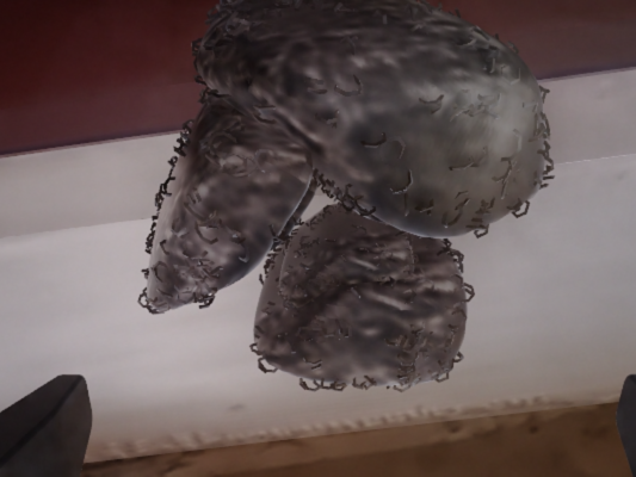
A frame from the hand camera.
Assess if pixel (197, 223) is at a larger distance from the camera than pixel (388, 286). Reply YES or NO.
NO
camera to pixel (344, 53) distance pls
13.7 cm
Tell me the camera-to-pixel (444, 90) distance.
14.3 cm
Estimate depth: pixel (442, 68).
14.3 cm
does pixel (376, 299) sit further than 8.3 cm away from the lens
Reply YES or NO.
YES
